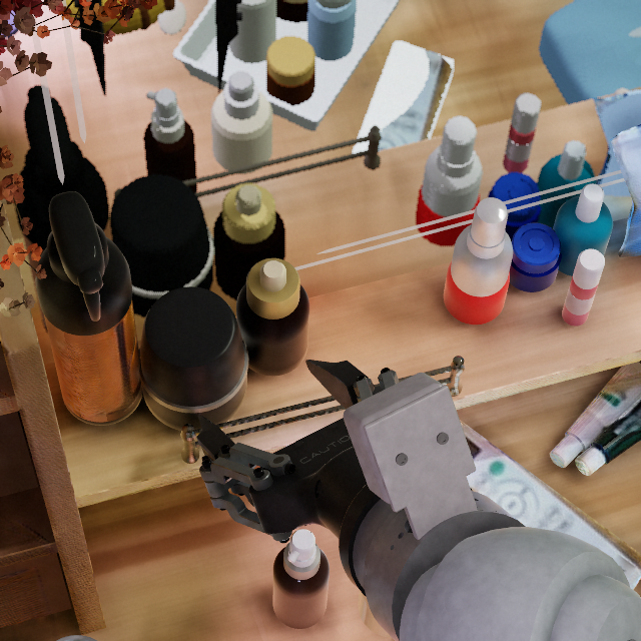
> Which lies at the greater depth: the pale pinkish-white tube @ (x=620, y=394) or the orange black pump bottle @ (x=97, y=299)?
The farther one is the pale pinkish-white tube.
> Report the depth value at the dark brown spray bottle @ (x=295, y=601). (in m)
Maybe 1.18 m.
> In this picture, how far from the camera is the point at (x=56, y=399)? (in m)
The camera is 1.18 m from the point at (x=56, y=399).
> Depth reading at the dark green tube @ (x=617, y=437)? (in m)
It's roughly 1.27 m from the lens.
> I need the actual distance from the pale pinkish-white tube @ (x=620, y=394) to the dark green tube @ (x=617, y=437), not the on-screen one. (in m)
I get 0.03 m.
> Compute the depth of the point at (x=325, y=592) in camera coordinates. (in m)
Close to 1.19 m.
